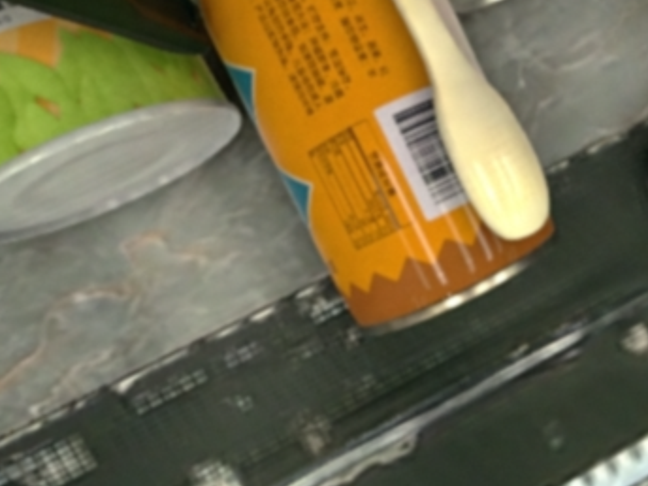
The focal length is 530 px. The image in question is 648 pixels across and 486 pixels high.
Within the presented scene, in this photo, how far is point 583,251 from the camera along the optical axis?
186mm

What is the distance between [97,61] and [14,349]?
12.2 cm

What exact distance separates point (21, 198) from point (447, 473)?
0.159 meters

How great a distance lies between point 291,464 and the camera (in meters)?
0.200

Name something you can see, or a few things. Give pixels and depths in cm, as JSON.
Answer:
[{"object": "orange canister", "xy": [287, 31], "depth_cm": 13.1}]

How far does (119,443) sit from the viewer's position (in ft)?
0.670

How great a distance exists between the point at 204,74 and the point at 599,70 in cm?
14.4

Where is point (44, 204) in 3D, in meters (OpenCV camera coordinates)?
(-0.073, -0.011, 0.169)

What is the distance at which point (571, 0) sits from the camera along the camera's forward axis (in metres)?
0.187

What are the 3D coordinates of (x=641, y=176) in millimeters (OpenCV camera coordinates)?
(124, -26, 183)

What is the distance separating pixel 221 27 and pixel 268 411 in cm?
12.8

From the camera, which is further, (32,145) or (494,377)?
(494,377)

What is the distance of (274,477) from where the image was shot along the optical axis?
0.201 metres

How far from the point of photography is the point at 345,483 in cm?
19.6

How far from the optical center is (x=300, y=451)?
19.9 centimetres

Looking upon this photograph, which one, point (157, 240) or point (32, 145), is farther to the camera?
point (157, 240)

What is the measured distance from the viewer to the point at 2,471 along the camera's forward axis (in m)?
0.208
